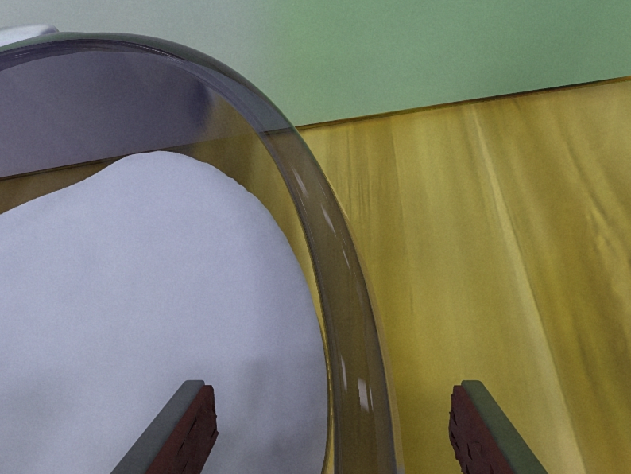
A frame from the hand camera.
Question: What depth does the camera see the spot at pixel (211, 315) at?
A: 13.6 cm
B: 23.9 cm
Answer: A: 13.6 cm

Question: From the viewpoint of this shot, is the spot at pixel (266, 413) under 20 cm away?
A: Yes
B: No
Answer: A: Yes

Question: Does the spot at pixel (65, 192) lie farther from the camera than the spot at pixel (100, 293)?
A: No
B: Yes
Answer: B: Yes

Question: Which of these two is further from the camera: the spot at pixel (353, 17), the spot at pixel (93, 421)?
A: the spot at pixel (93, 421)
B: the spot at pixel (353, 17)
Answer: B: the spot at pixel (353, 17)

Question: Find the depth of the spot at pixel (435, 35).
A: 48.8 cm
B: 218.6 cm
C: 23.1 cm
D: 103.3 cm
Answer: C: 23.1 cm

